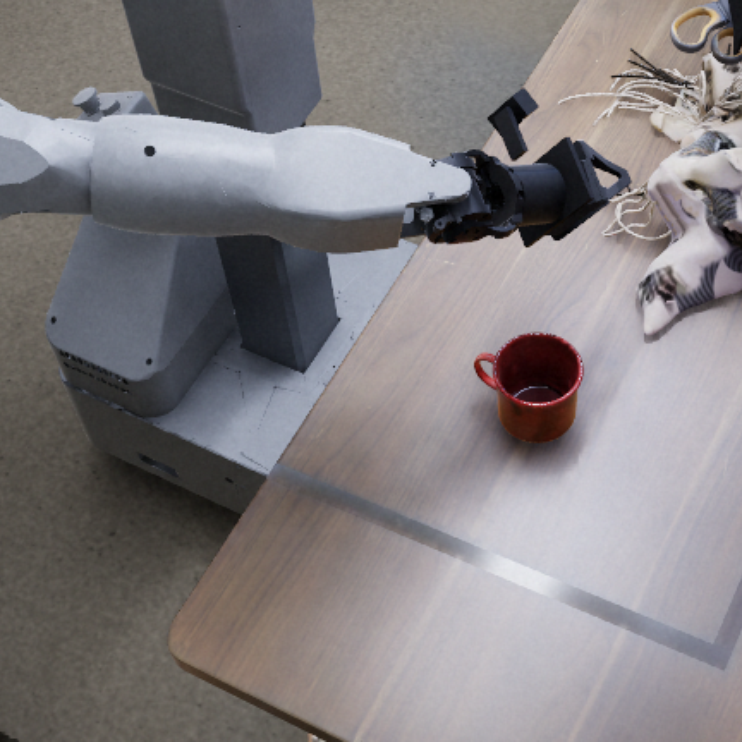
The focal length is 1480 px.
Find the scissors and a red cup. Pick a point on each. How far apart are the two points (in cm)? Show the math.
Scissors: at (722, 11), depth: about 159.2 cm
Red cup: at (547, 370), depth: about 153.9 cm
Gap in the image plane: about 43.2 cm
Depth gap = 159.2 - 153.9 = 5.3 cm
Total distance = sqrt(gap in the image plane^2 + depth gap^2) = sqrt(43.2^2 + 5.3^2) = 43.5 cm
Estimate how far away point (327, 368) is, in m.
2.359
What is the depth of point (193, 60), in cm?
179.4
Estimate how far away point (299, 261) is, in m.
2.185
